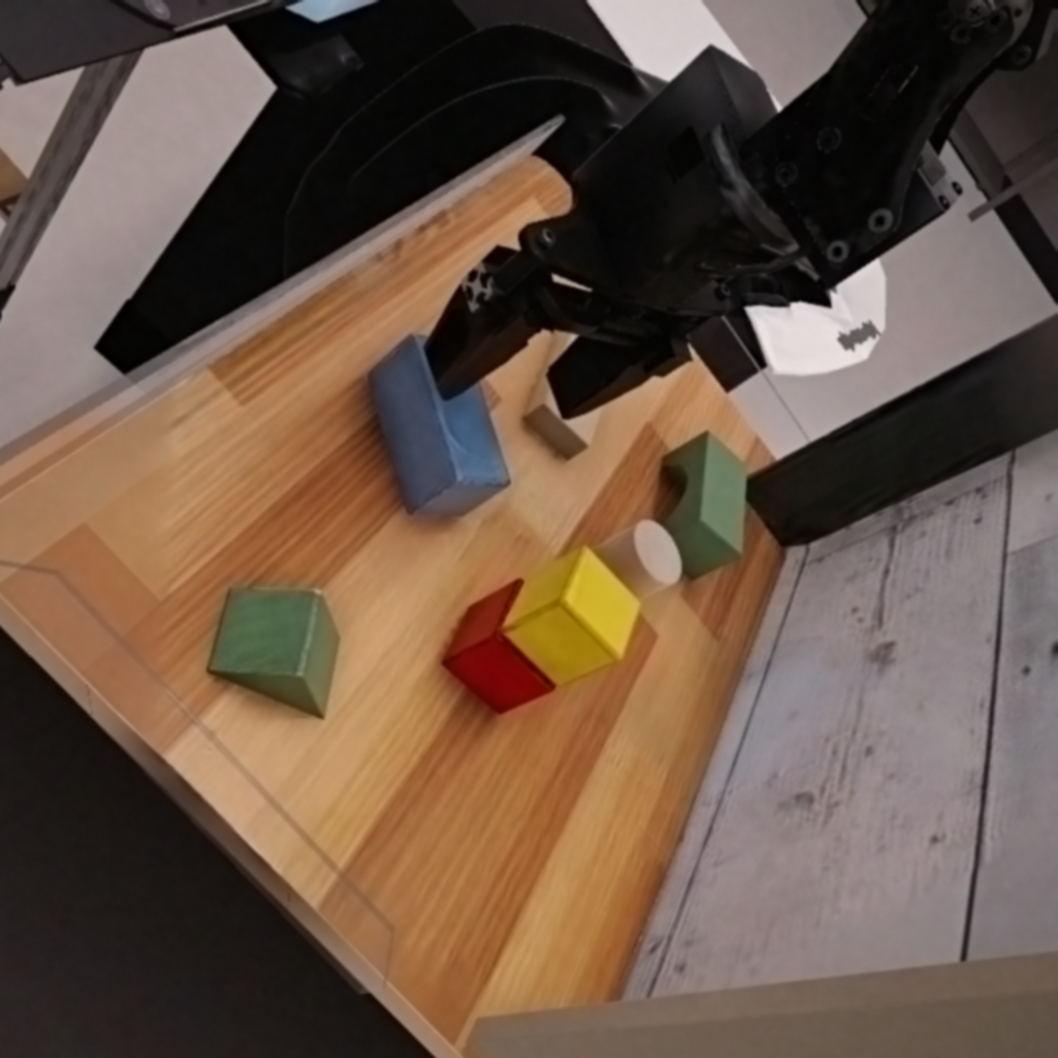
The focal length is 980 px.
The actual distance between the red cube at (503,662) and the yellow cube at (554,631) is close to 25 millimetres.
The estimated width of the green triangular block at (276,634) is 38 millimetres.
The distance between the lens and the yellow cube at (554,631) is 310 millimetres.
Comparing the green arch block at (704,545) with the green triangular block at (276,634), the nearer to the camera is the green triangular block.
